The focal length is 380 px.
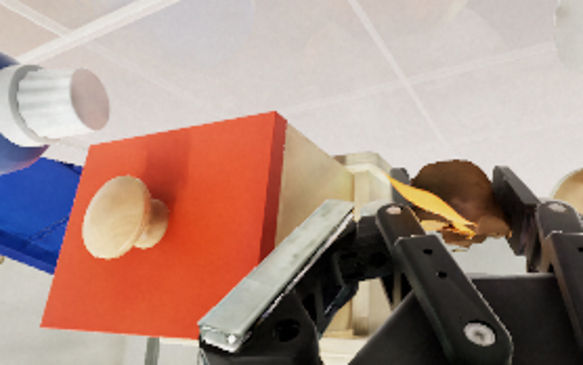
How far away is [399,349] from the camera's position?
0.239 feet

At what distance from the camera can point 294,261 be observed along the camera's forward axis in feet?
0.304

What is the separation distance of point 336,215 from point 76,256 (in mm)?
139

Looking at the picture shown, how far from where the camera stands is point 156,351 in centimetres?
85.4

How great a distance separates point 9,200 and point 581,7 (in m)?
0.541

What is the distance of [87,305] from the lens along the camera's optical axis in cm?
18.1

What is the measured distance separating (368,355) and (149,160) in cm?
14.6

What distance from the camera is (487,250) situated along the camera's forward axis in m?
1.037

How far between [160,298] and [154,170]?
5.8 cm

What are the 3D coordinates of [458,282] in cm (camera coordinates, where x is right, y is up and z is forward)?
(3.7, -2.2, 7.7)

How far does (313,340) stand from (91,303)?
0.445 feet

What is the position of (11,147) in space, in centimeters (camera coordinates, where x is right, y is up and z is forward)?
(-8.3, 1.1, 13.8)

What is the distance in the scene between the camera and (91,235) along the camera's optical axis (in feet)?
0.525

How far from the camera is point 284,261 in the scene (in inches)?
3.67

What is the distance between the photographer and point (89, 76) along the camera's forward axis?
13.7cm

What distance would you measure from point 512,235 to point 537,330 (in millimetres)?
66

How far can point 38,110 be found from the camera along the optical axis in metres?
0.130

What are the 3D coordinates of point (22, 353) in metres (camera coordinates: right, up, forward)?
(-0.435, -0.290, 0.750)
